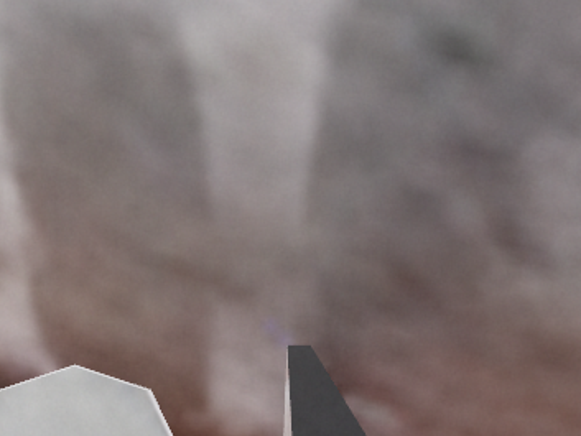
Along the camera's viewing axis, the surface at (404, 43) is 8 centimeters out.
A straight line from the surface at (88, 242) to the surface at (310, 132) would be 2 centimeters long.
Along the camera's viewing axis, the surface at (310, 132) is 8 centimeters out.
The distance between the camera and the surface at (336, 102) comes out to 8 centimeters.
The z-distance from the camera to the surface at (392, 257) is 9 centimeters.
